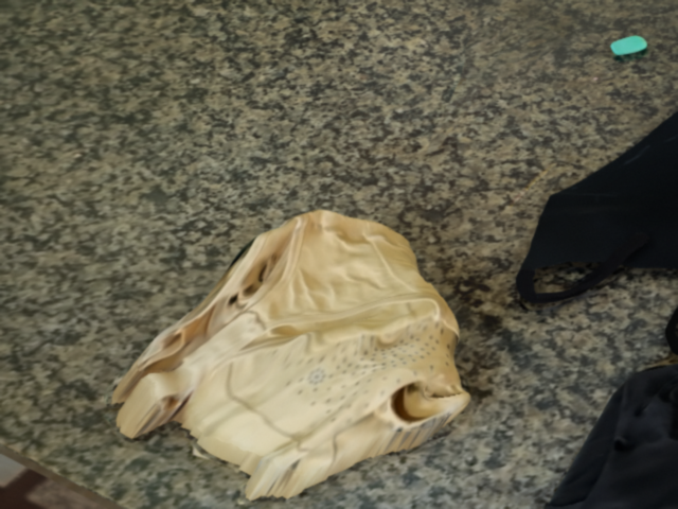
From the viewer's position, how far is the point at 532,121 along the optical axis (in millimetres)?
2121

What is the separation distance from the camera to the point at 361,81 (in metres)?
2.242

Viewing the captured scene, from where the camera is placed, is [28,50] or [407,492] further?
[28,50]

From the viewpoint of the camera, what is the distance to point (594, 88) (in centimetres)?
214.3

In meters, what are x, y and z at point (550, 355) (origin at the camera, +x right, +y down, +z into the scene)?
(0.161, 0.077, 1.844)

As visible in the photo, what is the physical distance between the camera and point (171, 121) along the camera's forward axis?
2258mm

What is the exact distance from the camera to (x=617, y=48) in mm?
2179

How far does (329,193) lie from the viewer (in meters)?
2.097

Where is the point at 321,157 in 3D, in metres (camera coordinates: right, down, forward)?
(-0.015, -0.086, 2.148)

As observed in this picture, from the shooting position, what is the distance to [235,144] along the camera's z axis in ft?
7.212

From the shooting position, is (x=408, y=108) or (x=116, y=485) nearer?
(x=116, y=485)

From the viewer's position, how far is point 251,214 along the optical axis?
82.55 inches

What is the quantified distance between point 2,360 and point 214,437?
25.3cm

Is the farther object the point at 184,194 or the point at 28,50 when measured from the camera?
the point at 28,50

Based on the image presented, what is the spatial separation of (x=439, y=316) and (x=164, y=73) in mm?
597

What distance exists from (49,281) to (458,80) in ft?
1.378

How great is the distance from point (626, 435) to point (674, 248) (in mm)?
227
